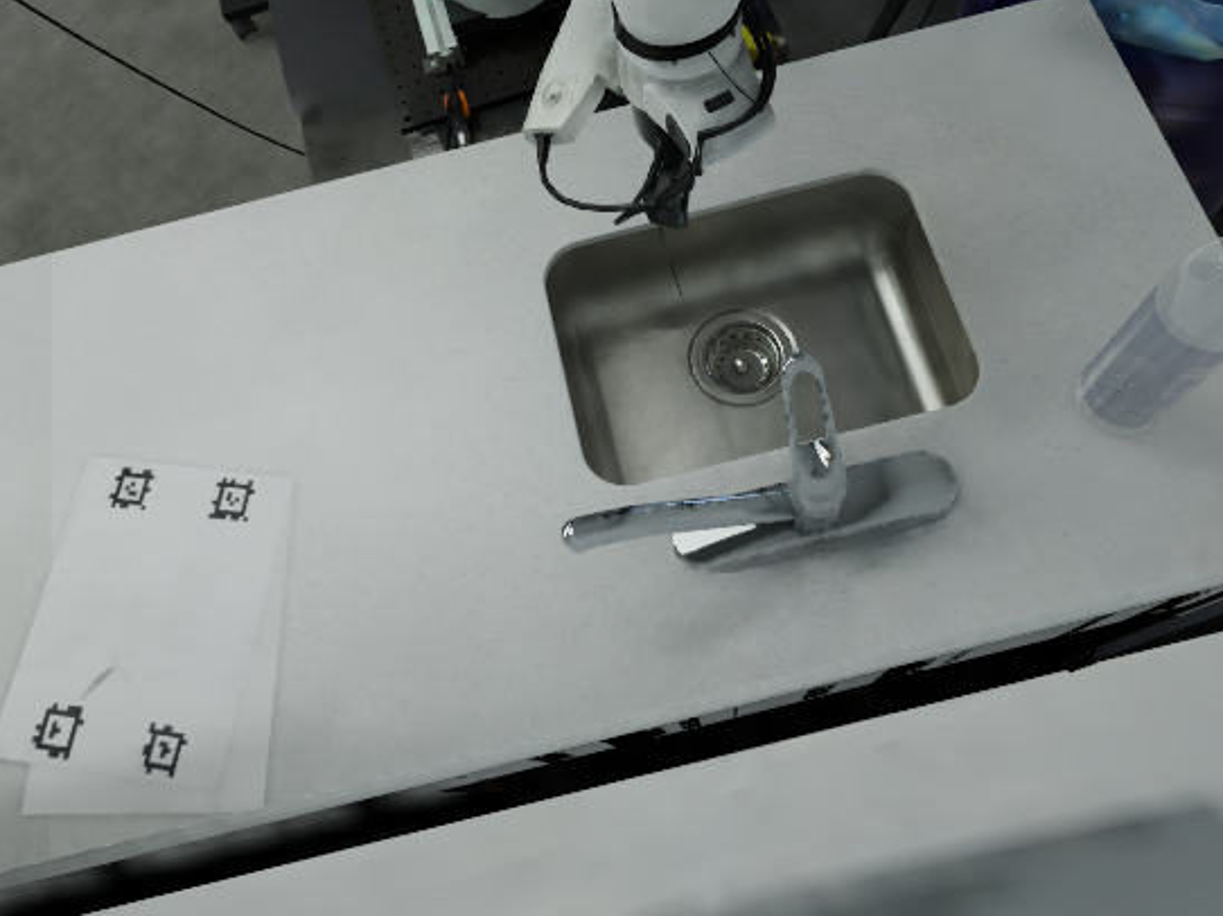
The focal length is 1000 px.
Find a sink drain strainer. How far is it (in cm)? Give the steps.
Position in the image: (741, 364)
Opposite edges: (706, 359), (777, 359)
Span in the image = 777 − 706 = 71 px
Physical span ≈ 8.1 cm
Depth = focal length × physical span ÷ span in the image = 1000 × 8.1 ÷ 71 = 114.1 cm
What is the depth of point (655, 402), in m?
1.102
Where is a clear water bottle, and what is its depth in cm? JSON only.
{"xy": [1201, 292], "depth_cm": 67.3}
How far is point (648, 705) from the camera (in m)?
0.837
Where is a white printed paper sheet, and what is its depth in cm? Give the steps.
Position in the image: (165, 626)
Opposite edges: (101, 773), (178, 467)
Span in the image = √((178 − 101)² + (773 − 467)²) = 316 px
Physical span ≈ 27.6 cm
Depth = focal length × physical span ÷ span in the image = 1000 × 27.6 ÷ 316 = 87.3 cm
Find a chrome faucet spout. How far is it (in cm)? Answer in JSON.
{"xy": [603, 524], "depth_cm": 75.6}
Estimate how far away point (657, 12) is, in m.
0.617
